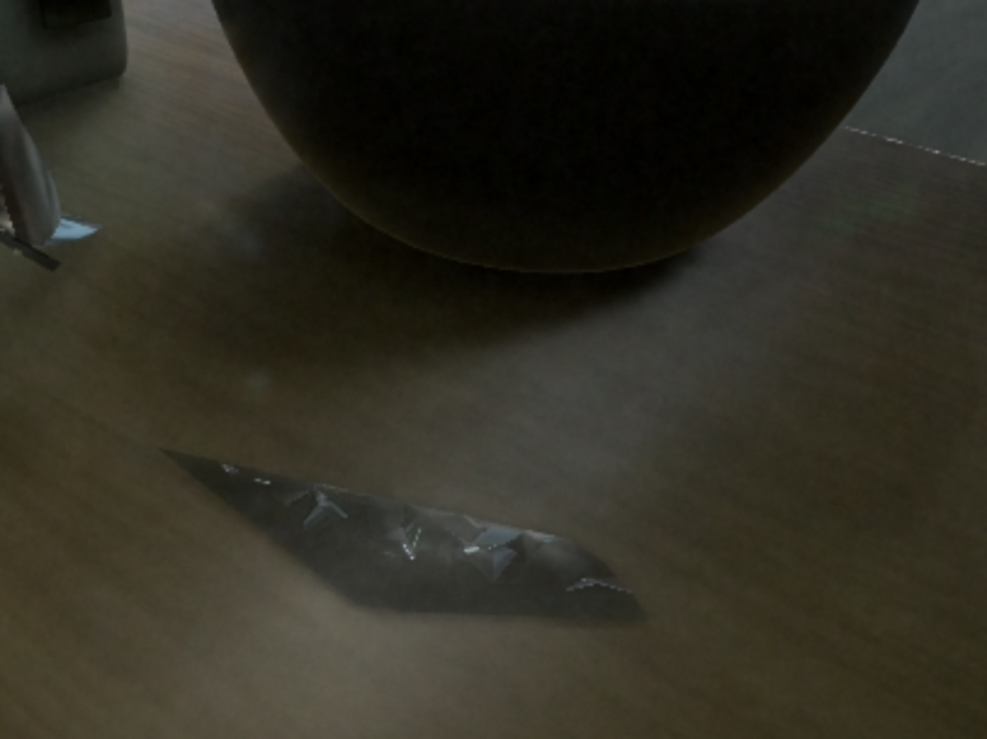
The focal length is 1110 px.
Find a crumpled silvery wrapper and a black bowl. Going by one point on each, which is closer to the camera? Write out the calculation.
Crumpled silvery wrapper: pixel (6, 198), depth ≈ 23.3 cm
Black bowl: pixel (514, 42), depth ≈ 19.5 cm
Compare the depths: 19.5 < 23.3
Closer: black bowl
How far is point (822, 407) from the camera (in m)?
0.22
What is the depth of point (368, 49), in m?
0.21
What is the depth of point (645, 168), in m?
0.21
